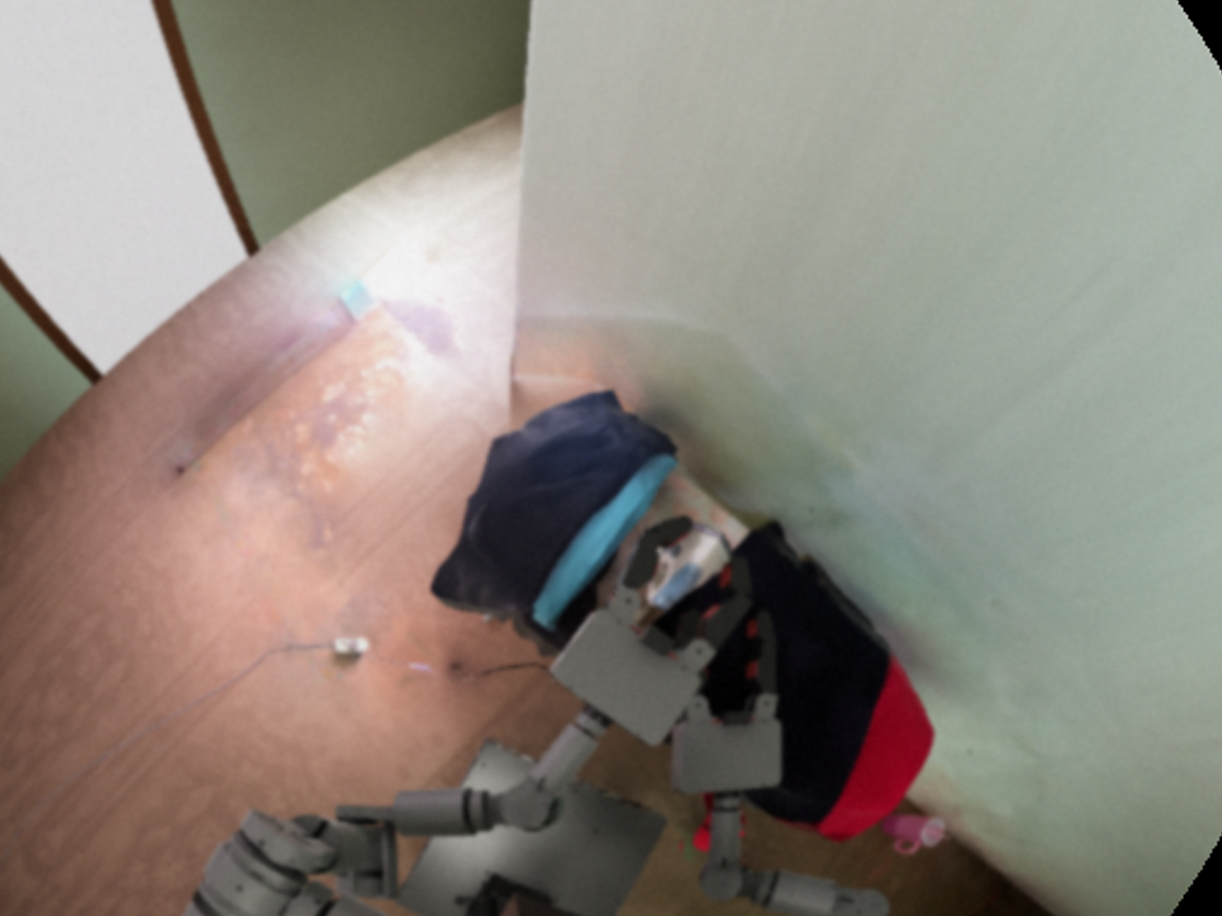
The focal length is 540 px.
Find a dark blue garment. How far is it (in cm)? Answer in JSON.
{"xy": [514, 512], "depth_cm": 93.6}
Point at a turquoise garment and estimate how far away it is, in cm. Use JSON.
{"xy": [557, 591], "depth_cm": 87.5}
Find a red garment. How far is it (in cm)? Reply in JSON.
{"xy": [895, 741], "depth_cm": 78.7}
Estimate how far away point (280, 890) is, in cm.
33.8
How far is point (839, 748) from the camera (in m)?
0.78
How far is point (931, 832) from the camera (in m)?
1.17
